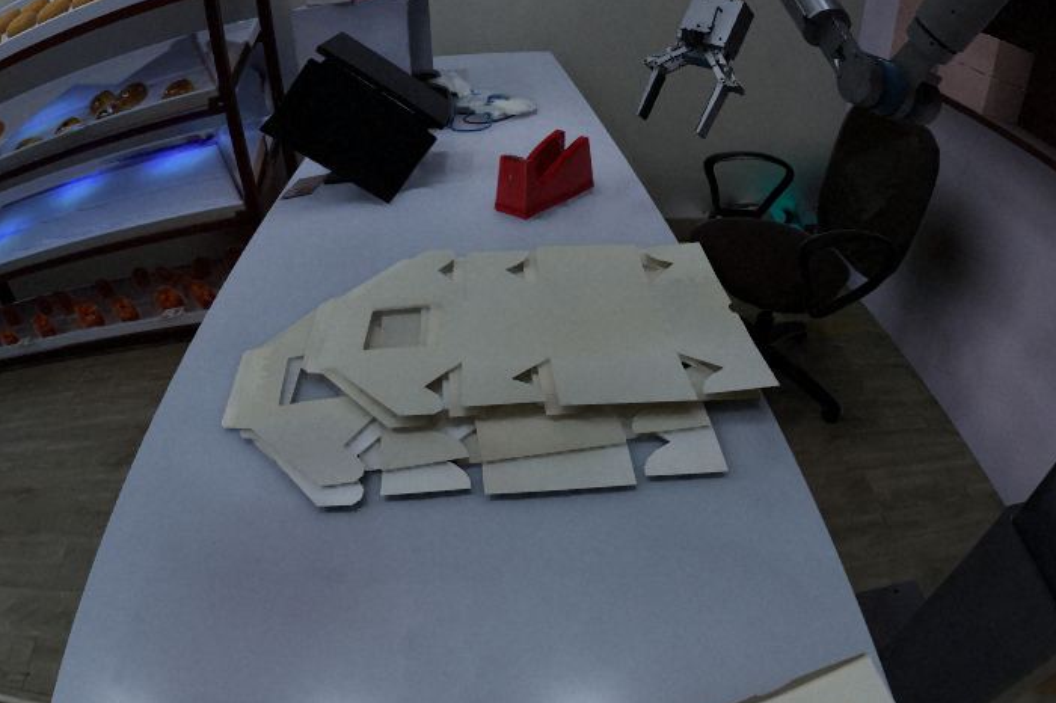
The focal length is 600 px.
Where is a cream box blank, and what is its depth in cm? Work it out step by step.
Pixel: (635, 341)
Endpoints: (327, 337), (739, 315)
Size in the image = sqrt((739 - 327)**2 + (337 - 315)**2) = 413 px
Actual size ~ 44.2 cm
Distance from the camera = focal length * actual size / size in the image = 600 * 44.2 / 413 = 64.2 cm
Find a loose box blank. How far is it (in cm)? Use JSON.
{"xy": [310, 430], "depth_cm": 52.2}
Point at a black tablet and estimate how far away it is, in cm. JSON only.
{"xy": [385, 128], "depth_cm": 87.1}
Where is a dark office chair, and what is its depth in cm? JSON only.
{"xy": [756, 266], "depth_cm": 147.2}
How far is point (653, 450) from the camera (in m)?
0.519
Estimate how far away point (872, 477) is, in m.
1.583
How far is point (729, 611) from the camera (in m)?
0.406
